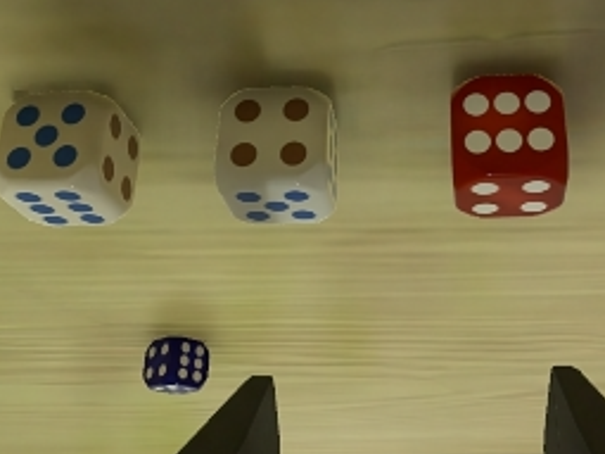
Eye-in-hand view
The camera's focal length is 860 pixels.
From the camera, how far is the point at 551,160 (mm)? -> 97
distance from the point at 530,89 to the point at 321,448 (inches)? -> 12.9
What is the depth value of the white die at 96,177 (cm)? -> 10.9
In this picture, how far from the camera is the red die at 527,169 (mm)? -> 97
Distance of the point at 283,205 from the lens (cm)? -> 10.9
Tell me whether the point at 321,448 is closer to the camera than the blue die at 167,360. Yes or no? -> No
